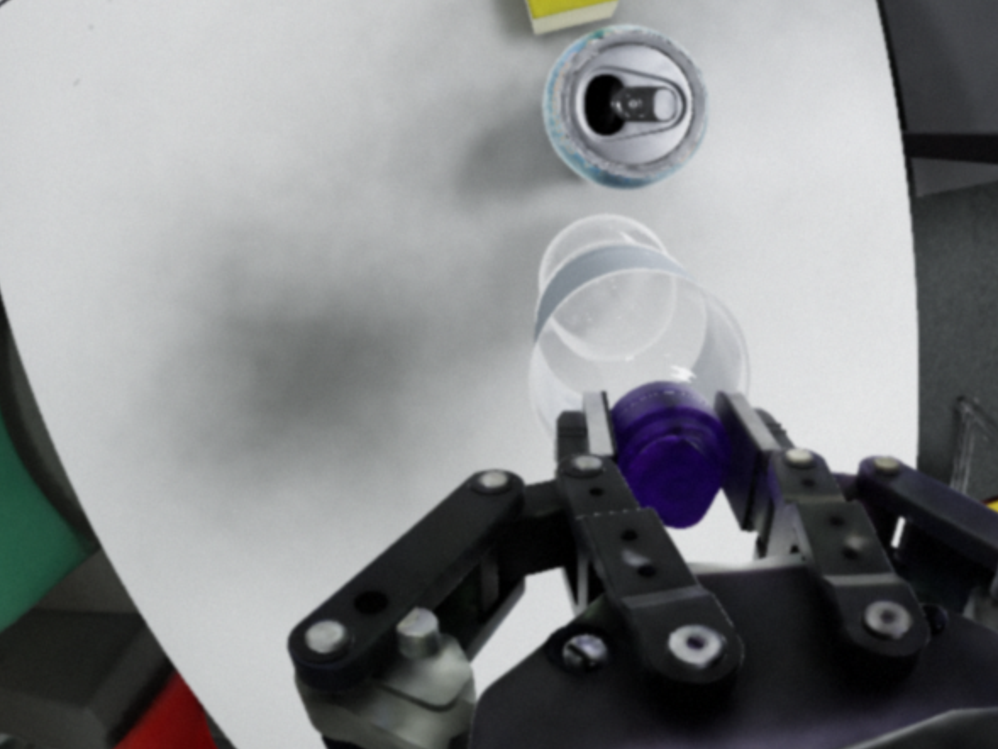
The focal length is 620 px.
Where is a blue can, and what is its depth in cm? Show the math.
Position in the image: (654, 114)
Edges: (567, 49), (684, 165)
Apparent size = sqrt((684 - 567)**2 + (165 - 49)**2) = 165 px
Physical size ~ 6.2 cm
Distance from the camera = focal length * physical size / apparent size = 620 * 6.2 / 165 = 23.3 cm
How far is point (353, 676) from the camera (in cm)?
6.7
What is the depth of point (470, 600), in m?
0.102
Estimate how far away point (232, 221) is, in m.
0.386
